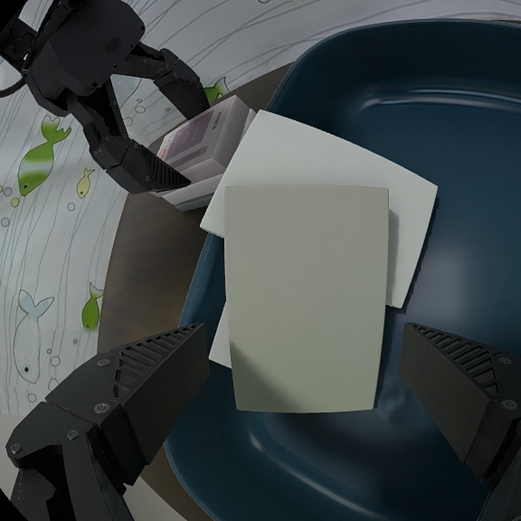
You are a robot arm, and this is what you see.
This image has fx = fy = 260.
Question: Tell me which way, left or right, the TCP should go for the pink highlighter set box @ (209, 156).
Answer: left

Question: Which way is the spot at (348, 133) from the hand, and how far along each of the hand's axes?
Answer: 3.8 cm right, then 13.9 cm up, then 7.8 cm forward

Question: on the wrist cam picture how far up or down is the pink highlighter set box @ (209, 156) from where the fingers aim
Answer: 11.5 cm up

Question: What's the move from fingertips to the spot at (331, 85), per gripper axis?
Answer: 2.4 cm right, then 18.0 cm up, then 6.7 cm forward

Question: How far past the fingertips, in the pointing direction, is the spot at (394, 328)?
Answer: about 1.1 cm

